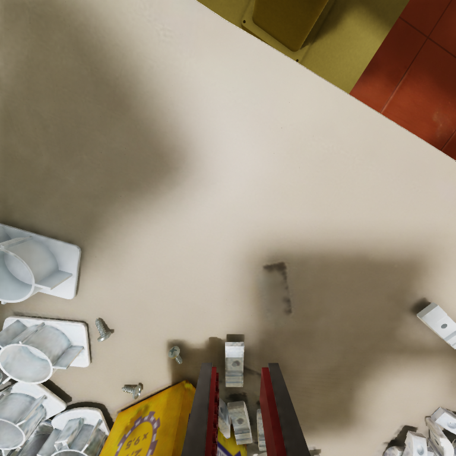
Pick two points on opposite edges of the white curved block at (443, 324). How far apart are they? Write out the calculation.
Actual span ~ 1.0 cm
Endpoints: (435, 333), (450, 317)
Apparent span = sqrt((450 - 435)**2 + (333 - 317)**2) = 22 px
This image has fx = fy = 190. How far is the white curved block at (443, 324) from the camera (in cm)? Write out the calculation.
Depth = focal length * actual span / apparent span = 190 * 1.0 / 22 = 8.6 cm
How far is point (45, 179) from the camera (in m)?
0.080
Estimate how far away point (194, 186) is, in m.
0.080
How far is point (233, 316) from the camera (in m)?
0.099
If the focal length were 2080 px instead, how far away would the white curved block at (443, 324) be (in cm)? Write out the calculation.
Depth = focal length * actual span / apparent span = 2080 * 1.0 / 22 = 94.5 cm
